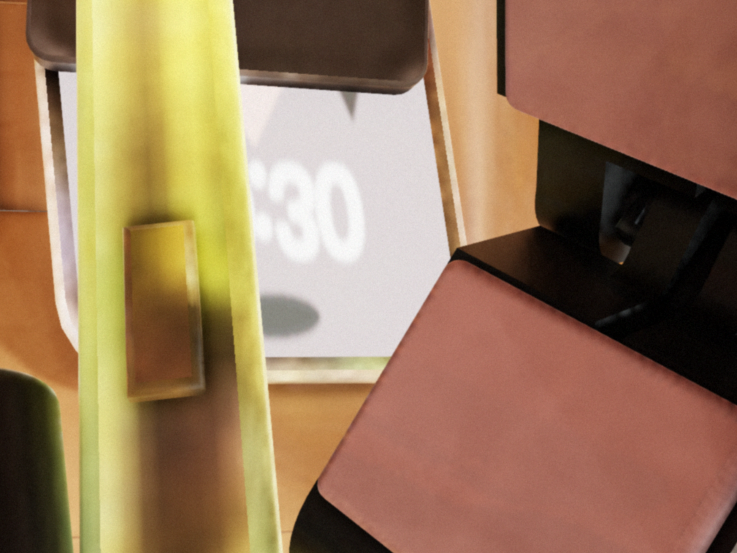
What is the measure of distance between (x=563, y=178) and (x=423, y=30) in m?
0.138

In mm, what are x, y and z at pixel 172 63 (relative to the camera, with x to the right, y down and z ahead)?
(-18, -20, 99)

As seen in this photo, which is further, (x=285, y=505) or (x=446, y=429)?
(x=285, y=505)

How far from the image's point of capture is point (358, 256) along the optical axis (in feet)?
0.698

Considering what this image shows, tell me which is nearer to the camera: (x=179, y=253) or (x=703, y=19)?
(x=703, y=19)

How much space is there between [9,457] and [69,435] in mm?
122

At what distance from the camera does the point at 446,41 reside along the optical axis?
0.245m

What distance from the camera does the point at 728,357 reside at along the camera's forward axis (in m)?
0.068

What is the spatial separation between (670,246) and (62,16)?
0.153 meters

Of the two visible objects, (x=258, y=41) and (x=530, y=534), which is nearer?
(x=530, y=534)

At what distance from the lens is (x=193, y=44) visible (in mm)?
100

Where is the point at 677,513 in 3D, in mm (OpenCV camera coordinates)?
(17, 13, 61)

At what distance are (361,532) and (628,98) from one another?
0.033 m

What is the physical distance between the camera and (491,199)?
0.690ft

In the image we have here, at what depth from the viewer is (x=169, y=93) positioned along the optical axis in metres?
0.098

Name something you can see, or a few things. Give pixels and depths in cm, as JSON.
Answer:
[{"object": "yellow utility knife", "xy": [152, 174], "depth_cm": 9.4}]

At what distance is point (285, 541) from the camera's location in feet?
0.566

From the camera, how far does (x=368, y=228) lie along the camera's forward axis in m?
0.214
